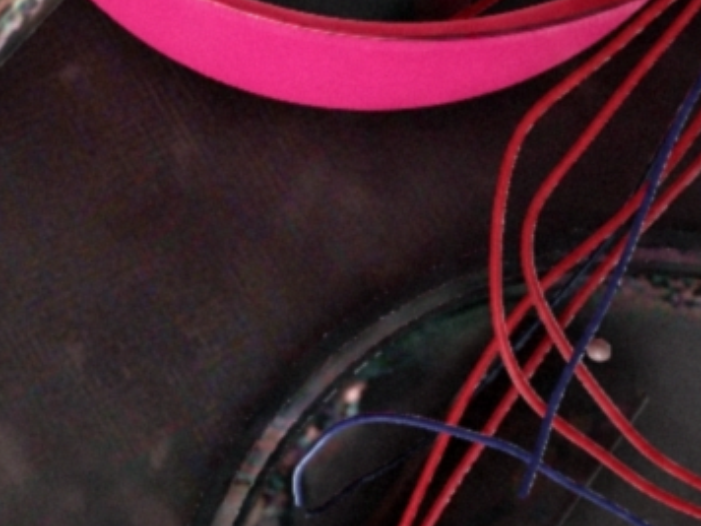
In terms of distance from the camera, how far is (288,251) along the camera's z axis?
259mm

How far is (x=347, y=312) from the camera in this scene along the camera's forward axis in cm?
25.9

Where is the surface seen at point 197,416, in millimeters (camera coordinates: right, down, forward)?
(-19, 20, 255)

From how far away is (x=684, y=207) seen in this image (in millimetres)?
264

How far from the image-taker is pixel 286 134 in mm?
262

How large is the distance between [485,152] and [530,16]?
0.162 ft

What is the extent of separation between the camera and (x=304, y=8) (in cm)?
24.4

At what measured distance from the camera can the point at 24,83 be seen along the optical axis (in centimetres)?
26.0

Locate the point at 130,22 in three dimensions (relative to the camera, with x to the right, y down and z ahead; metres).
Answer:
(-0.028, -0.031, 0.252)

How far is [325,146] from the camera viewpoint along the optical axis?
0.859 feet

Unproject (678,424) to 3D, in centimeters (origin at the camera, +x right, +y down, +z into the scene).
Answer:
(4.1, 2.0, 25.6)

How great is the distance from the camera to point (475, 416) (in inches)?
9.49

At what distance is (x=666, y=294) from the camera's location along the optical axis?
0.259 m
